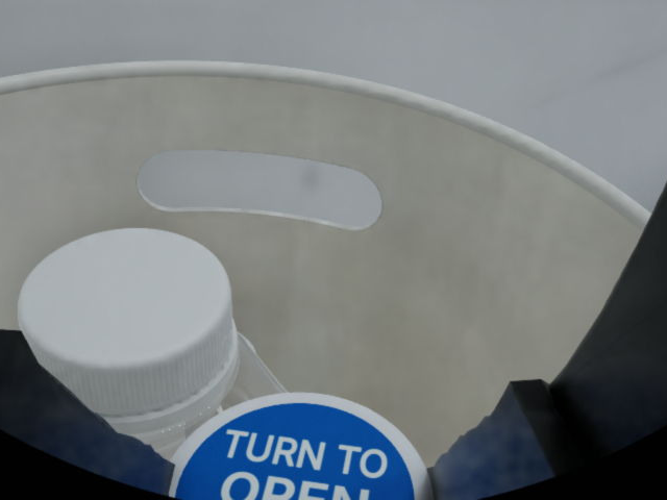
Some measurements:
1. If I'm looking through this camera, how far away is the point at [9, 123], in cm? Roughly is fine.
19 cm
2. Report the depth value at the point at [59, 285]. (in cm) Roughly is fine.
16 cm
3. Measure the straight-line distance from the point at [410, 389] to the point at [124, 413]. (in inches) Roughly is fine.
4 in
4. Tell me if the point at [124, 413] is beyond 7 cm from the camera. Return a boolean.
true
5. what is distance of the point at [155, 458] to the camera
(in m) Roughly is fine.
0.08 m
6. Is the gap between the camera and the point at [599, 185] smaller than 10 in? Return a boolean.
true
